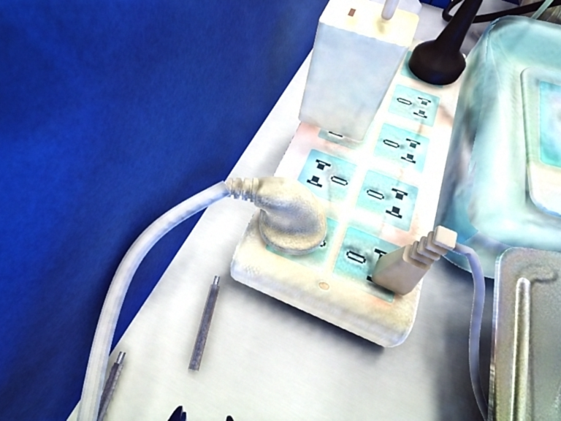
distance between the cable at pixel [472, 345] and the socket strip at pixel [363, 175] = 10.0 centimetres
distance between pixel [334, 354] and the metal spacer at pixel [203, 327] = 7.2 centimetres
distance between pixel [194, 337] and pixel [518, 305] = 15.5 centimetres
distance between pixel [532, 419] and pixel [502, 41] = 23.1 centimetres
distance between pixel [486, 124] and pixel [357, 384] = 16.8 centimetres
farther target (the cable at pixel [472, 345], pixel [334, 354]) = pixel [334, 354]
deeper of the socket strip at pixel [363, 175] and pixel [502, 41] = pixel [502, 41]
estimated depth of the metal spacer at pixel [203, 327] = 17.2 centimetres
